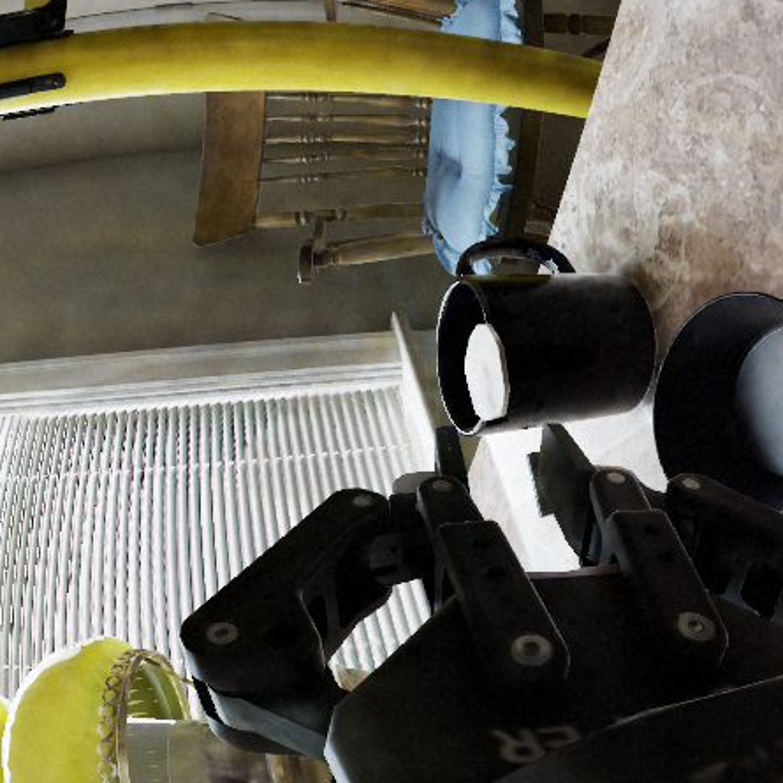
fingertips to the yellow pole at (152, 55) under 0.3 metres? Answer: No.
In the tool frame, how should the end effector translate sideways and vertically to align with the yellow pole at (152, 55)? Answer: 0.225 metres to the left, 0.215 metres up.
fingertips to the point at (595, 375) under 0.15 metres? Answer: Yes.
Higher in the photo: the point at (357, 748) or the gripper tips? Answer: The gripper tips.
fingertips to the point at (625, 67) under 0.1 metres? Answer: No.
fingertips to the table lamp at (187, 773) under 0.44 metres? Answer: Yes.
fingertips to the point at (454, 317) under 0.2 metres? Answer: Yes.
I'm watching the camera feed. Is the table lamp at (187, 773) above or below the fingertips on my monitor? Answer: Below.
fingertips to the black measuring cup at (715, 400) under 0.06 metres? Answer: No.
